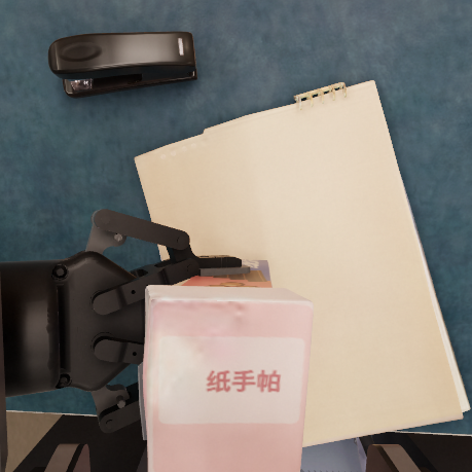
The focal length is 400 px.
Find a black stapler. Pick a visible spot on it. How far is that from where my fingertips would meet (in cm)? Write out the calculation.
Where the fingertips would meet: at (227, 468), depth ≈ 10.7 cm
Black stapler: at (106, 52), depth ≈ 30.6 cm
Ahead = object depth - fingertip depth = 30.6 - 10.7 = 19.9 cm
Right of the fingertips ≈ -7.9 cm
Down from the fingertips ≈ -20.9 cm
Straight-line distance = √(ahead² + right² + down²) = √(19.9² + (-7.9)² + (-20.9)²) = 29.9 cm
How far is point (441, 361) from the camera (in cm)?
34.1
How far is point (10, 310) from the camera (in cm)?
19.4
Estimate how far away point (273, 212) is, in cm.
34.8
